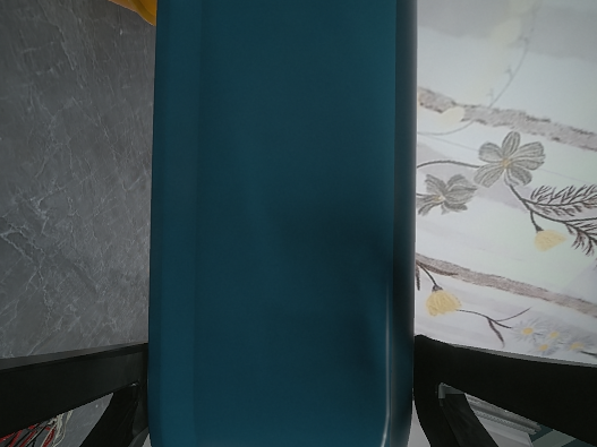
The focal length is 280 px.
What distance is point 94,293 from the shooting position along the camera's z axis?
0.331 meters

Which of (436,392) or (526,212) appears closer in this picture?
(436,392)

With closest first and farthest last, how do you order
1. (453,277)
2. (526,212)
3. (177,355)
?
(177,355) < (526,212) < (453,277)

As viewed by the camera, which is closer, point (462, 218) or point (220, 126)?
point (220, 126)

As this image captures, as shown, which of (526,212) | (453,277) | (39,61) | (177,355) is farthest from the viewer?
(453,277)

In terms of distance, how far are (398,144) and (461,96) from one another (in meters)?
0.480

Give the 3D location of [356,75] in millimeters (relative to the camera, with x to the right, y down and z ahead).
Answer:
(14, -37, 72)

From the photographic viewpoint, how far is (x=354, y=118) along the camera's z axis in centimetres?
7.1

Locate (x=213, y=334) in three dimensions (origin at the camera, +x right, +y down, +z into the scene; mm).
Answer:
(-22, 28, 71)

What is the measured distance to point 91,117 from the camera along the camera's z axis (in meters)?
0.248

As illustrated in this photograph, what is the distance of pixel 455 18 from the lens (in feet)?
1.338

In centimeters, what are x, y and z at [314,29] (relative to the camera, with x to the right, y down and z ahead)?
(0.4, -4.9, 7.2)

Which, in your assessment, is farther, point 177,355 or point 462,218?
point 462,218

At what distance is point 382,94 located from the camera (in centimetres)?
7.1

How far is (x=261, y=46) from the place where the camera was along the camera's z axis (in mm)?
72

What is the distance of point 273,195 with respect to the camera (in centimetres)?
7.1

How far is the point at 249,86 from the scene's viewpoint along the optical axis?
72 mm

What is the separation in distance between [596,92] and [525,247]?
26.8 cm

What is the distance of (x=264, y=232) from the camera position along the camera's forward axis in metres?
0.071

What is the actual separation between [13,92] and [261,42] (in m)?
0.219

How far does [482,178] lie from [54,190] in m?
0.601

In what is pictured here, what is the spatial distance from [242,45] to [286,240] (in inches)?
2.03

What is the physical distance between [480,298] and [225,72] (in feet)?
2.372
